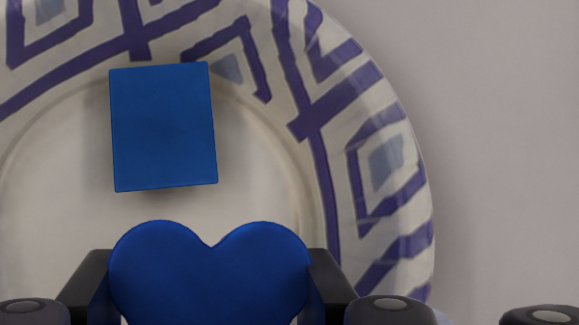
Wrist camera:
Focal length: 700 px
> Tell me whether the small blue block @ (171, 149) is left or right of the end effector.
left
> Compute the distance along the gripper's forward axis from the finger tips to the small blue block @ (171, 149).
roughly 6.1 centimetres
